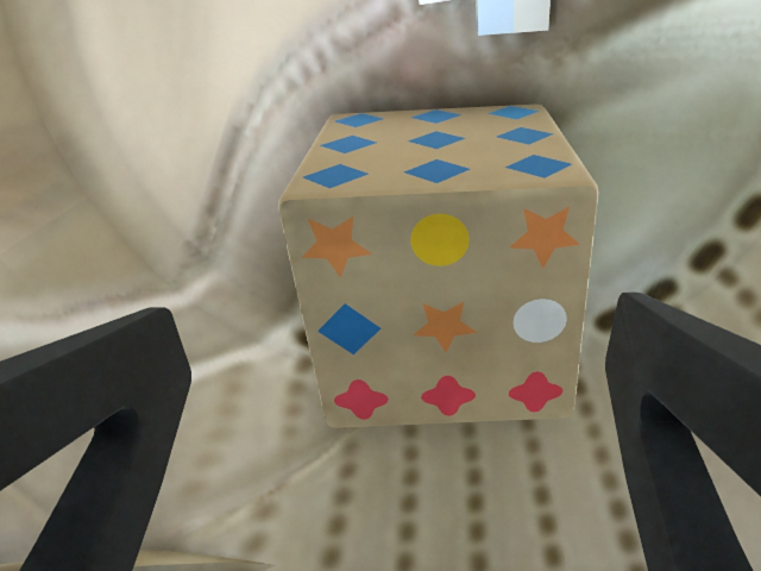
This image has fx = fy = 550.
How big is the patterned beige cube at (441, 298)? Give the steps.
Actual size ≈ 7.2 cm
Opposite edges: (434, 109), (447, 423)
Apparent size = sqrt((447 - 434)^2 + (423 - 109)^2) = 314 px
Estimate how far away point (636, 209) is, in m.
0.156
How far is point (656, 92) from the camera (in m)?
0.139
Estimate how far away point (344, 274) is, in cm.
10.0
